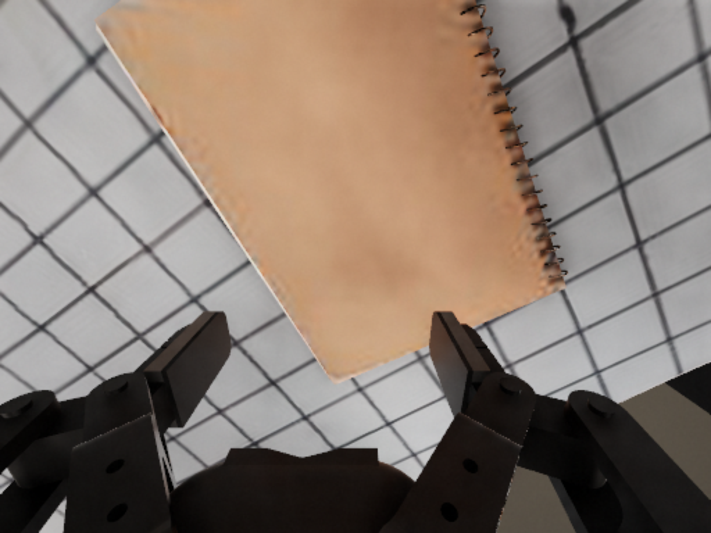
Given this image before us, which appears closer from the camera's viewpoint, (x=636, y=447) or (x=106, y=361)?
(x=636, y=447)

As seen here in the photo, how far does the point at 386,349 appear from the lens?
0.566ft

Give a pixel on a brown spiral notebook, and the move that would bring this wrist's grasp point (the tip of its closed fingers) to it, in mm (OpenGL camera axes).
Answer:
(382,203), offset (25, 57, -20)

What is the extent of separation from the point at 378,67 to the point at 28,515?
0.177 meters

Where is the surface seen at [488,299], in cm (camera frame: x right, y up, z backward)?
(7.7, -1.9, -16.1)

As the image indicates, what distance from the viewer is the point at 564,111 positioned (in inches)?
5.53

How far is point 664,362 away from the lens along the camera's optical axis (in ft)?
0.631

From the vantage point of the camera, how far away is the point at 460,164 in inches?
5.39

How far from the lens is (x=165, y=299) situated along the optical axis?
0.573 feet

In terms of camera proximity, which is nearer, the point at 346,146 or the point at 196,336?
the point at 196,336

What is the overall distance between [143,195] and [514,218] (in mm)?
200

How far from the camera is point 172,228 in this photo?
0.160 metres

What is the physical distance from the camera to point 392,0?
0.379ft

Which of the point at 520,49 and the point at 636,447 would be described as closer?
the point at 636,447

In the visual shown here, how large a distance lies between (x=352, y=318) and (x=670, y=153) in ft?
0.629

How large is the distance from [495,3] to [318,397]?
243 mm

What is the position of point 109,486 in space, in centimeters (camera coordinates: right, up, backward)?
(-4.0, -3.6, -4.5)

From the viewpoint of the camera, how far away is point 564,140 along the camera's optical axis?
0.145m
